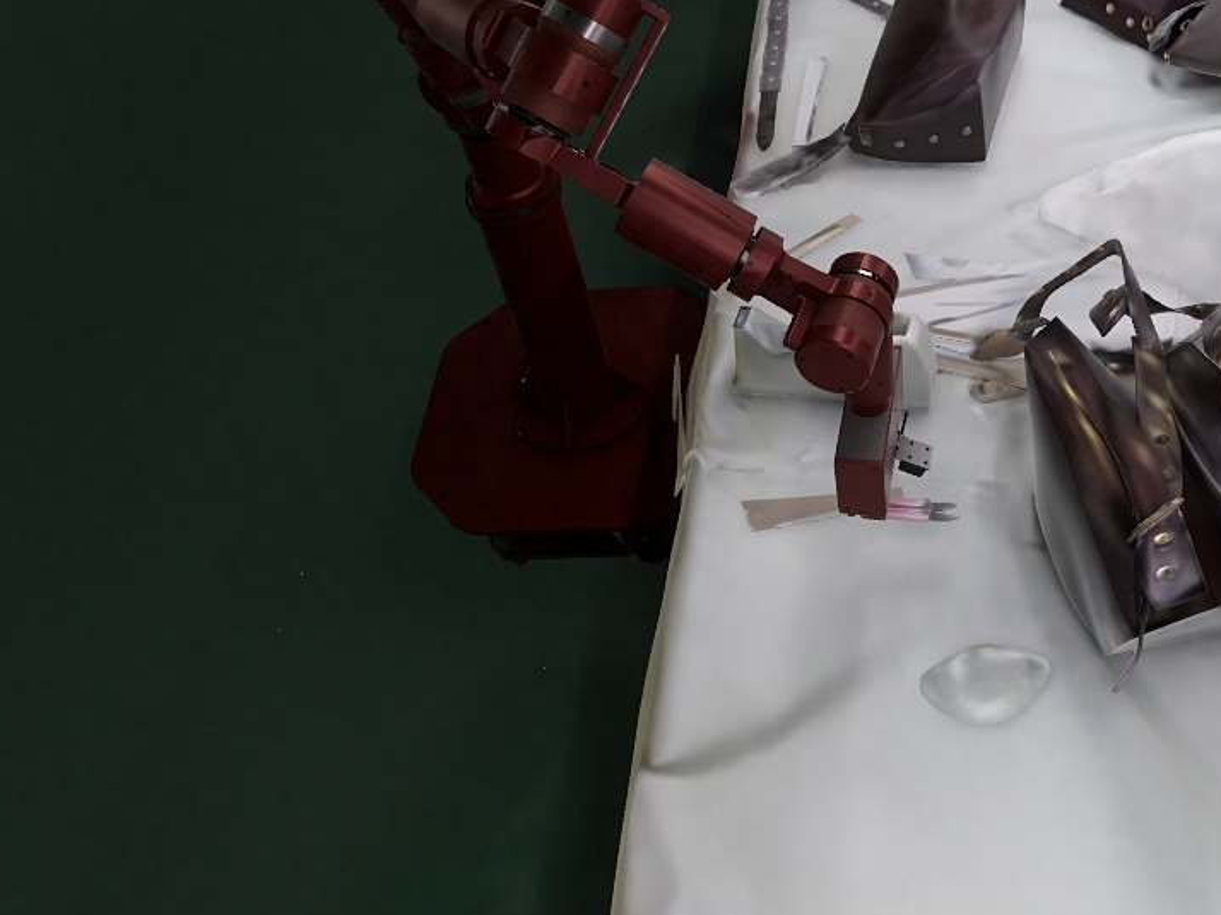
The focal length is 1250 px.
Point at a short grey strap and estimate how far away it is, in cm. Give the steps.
Pixel: (799, 161)
Edges: (735, 194), (849, 136)
Size in the image = √((849 - 735)² + (194 - 136)²) = 128 px
Actual size ≈ 16.9 cm
Depth = focal length × actual size / size in the image = 1250 × 16.9 / 128 = 165.0 cm
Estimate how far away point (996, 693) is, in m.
1.125
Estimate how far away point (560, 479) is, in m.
2.085
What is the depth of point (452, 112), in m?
1.673
